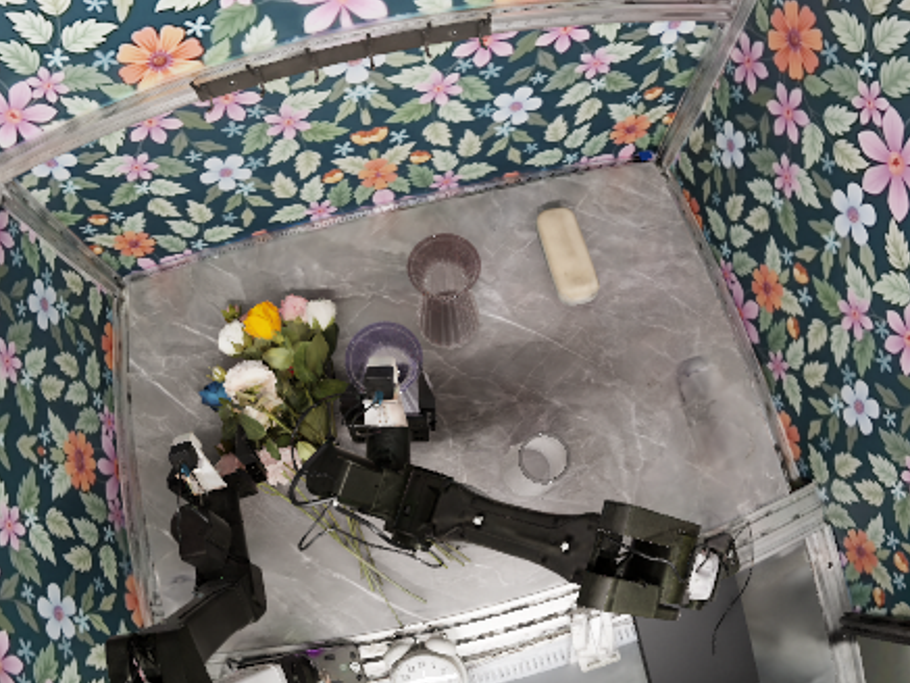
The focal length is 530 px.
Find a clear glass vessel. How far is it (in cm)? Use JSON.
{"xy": [532, 467], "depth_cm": 80.7}
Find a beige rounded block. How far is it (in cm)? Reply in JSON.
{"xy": [569, 280], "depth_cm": 88.3}
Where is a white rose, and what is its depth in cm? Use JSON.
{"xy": [255, 394], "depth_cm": 76.8}
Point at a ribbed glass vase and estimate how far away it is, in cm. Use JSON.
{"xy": [444, 307], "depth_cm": 74.5}
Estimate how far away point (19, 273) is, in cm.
63.6
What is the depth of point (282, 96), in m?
0.692
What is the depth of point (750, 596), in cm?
74.1
